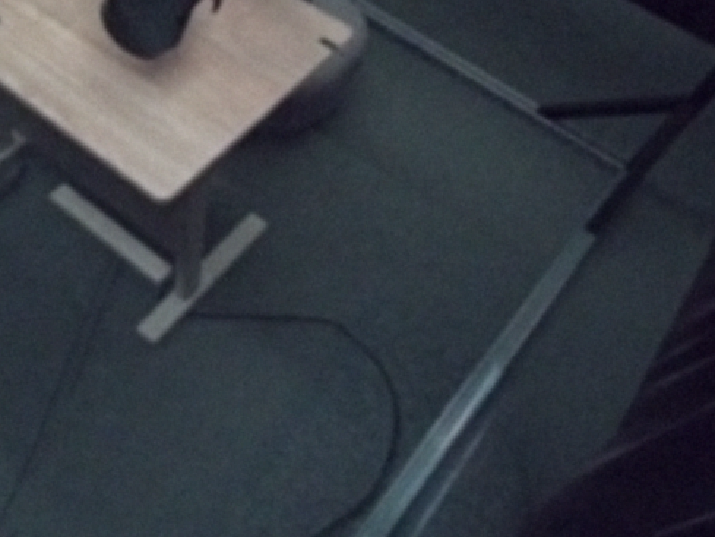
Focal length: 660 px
range to point (550, 144) (cm): 222
point (503, 157) camera range (cm): 215
point (19, 130) depth value (cm): 153
point (692, 471) camera distance (cm): 124
